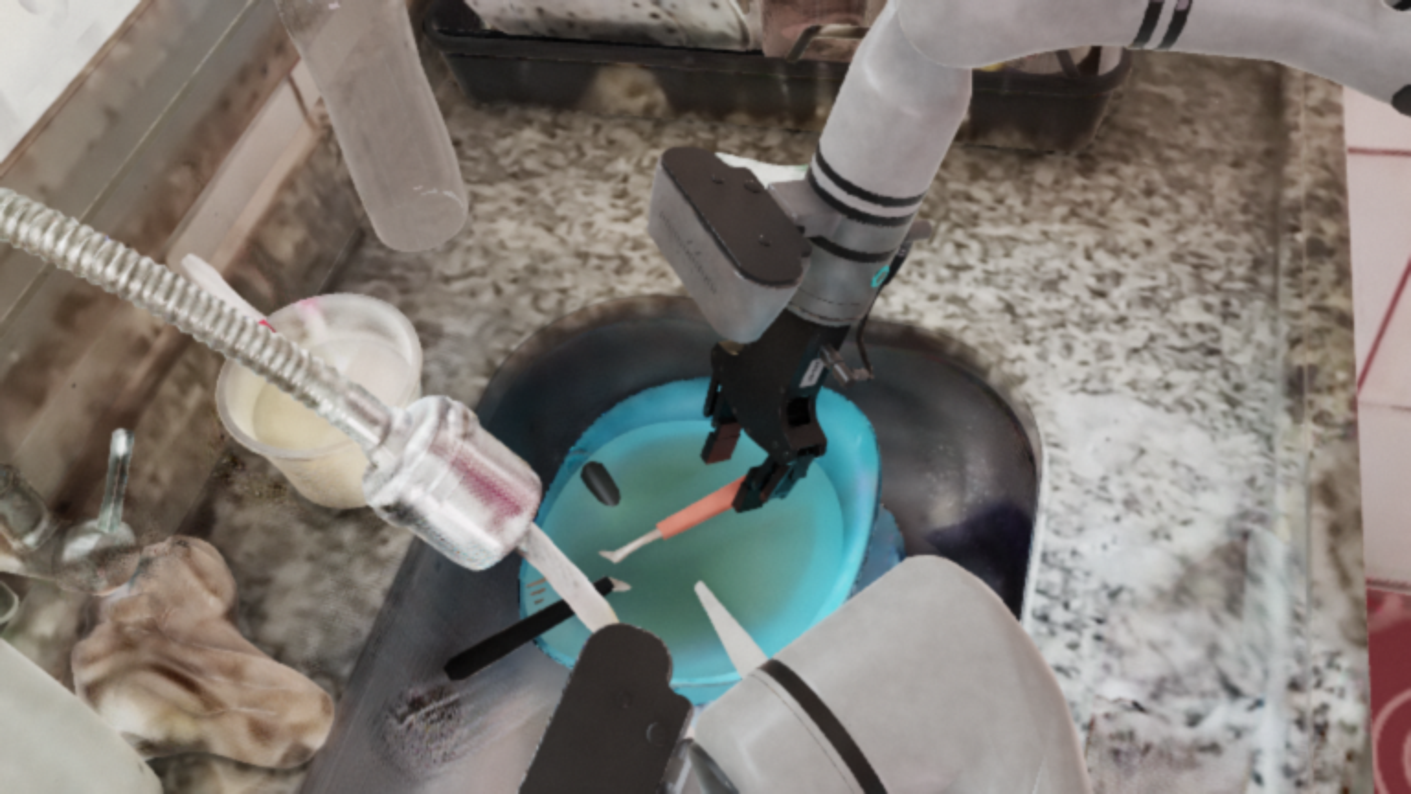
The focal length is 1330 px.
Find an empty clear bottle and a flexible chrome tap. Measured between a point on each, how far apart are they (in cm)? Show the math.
Empty clear bottle: pixel (373, 103), depth ≈ 75.1 cm
Flexible chrome tap: pixel (452, 458), depth ≈ 42.8 cm
Gap across the image ≈ 21.4 cm
Depth gap = 75.1 − 42.8 = 32.3 cm
Distance = √(gap across the image² + depth gap²) = √(21.4² + 32.3²) = 38.7 cm
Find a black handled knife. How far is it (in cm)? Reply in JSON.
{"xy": [537, 622], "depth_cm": 75.6}
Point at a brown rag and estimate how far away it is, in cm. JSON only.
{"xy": [169, 622], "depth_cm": 62.8}
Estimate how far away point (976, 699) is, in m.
0.323
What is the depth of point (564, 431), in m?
0.859
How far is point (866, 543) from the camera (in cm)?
73.1
